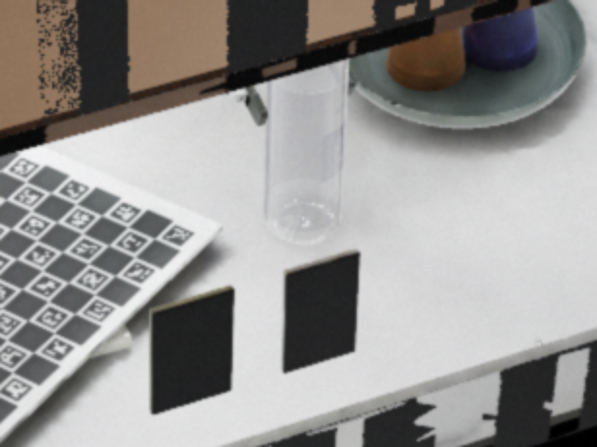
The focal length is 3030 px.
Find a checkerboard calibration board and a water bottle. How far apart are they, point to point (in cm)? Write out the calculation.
Checkerboard calibration board: pixel (37, 279), depth: about 274.3 cm
Water bottle: pixel (291, 194), depth: about 274.7 cm
Offset in the image plane: about 24.3 cm
Depth offset = 274.7 - 274.3 = 0.4 cm
Total distance = sqrt(offset in the image plane^2 + depth offset^2) = sqrt(24.3^2 + 0.4^2) = 24.3 cm
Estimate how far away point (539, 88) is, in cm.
294.1
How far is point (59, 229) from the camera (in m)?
2.79
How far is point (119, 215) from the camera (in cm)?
280.0
